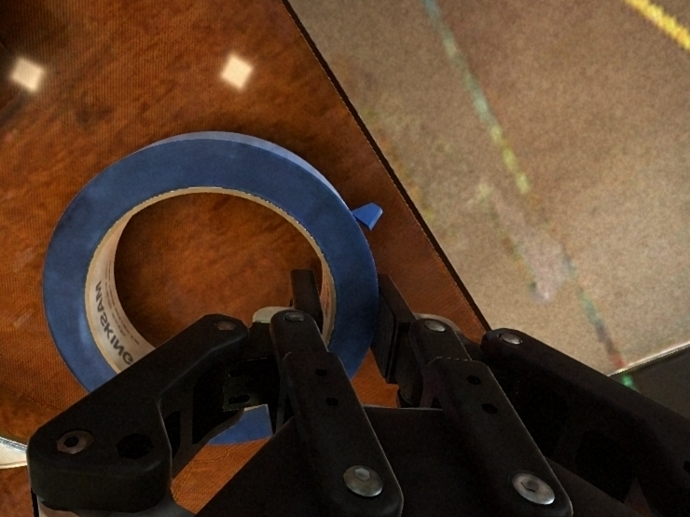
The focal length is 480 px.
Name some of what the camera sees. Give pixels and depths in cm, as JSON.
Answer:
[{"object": "blue tape roll", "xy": [77, 311], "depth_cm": 14.1}]

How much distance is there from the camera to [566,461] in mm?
119

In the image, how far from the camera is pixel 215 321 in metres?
0.117

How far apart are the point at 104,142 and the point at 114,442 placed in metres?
0.122

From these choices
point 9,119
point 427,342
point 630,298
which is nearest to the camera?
point 427,342

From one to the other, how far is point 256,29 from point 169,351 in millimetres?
113

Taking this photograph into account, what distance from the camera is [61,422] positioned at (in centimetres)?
7.6

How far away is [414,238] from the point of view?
0.194 metres

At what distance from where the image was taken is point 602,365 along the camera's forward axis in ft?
4.074

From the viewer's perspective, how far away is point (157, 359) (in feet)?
0.322

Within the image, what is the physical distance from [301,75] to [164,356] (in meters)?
0.110

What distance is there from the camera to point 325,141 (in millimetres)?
174

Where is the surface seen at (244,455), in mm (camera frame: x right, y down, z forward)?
(-49, 93, 222)

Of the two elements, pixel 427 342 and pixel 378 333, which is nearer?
pixel 427 342

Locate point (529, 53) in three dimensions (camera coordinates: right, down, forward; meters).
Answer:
(0.328, -0.380, 0.942)

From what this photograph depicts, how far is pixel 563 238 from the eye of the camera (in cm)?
109.8

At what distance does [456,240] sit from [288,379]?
99.3cm
